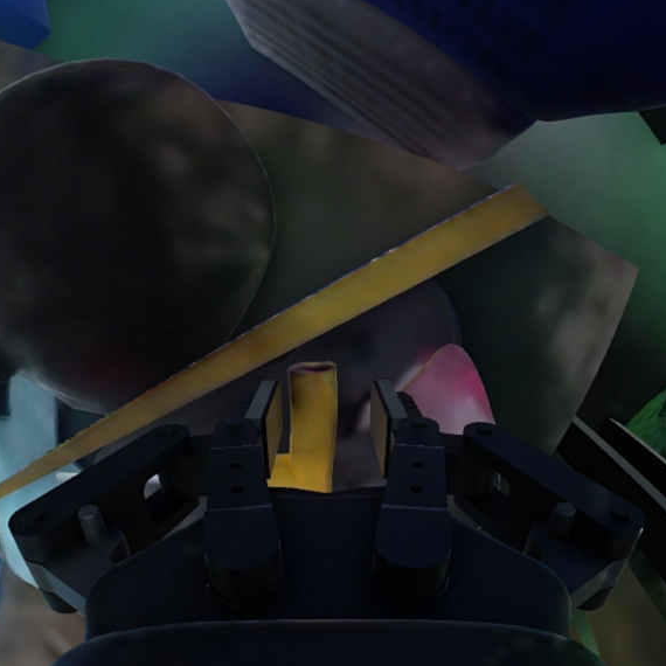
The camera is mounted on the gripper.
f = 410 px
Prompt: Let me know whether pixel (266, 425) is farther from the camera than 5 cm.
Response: Yes

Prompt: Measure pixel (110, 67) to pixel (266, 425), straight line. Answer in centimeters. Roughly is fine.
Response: About 17 cm

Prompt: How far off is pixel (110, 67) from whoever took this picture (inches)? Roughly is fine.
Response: About 5 in

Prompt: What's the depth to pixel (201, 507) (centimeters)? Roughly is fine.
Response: About 18 cm

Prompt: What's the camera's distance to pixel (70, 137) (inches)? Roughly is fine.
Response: About 5 in

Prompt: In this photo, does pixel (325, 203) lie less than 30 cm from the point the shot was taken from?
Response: Yes

